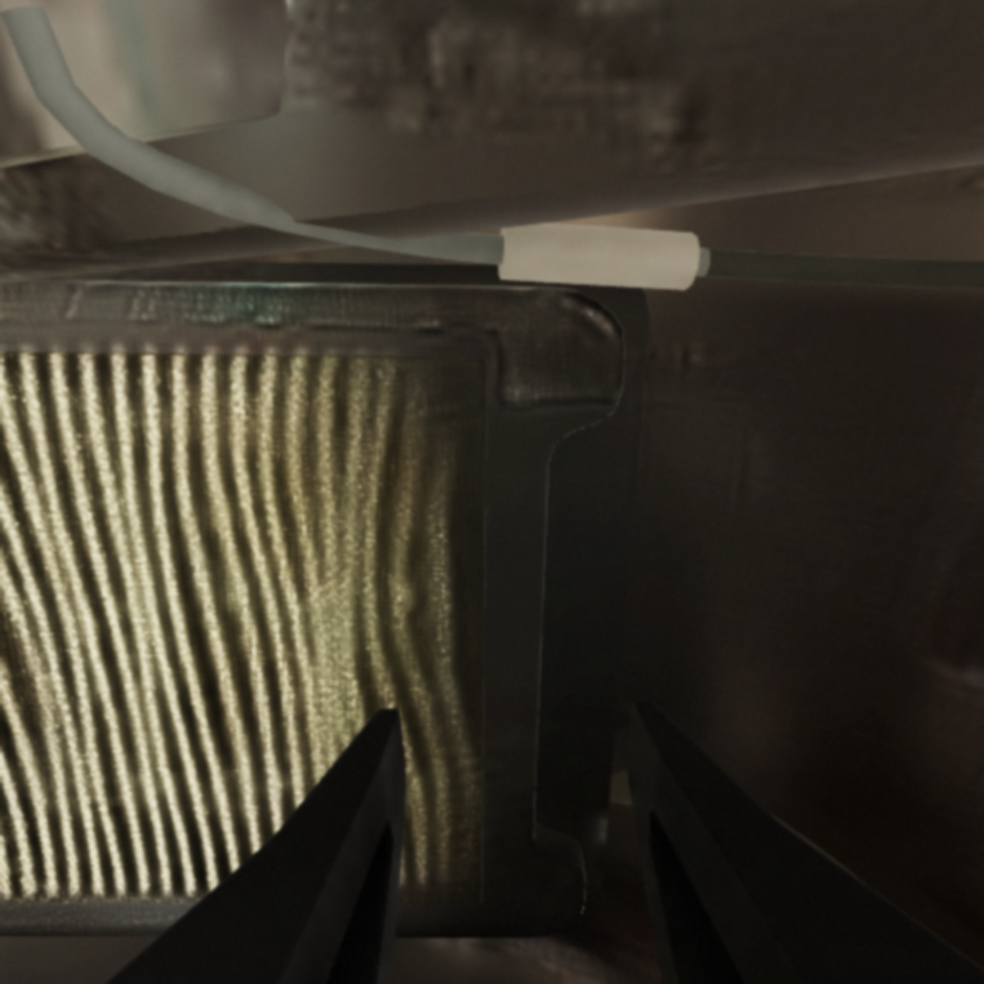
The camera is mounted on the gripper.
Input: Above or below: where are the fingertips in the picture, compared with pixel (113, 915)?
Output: above
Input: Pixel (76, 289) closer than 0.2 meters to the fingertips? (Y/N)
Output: Y
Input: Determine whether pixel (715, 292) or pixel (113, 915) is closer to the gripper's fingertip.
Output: pixel (715, 292)
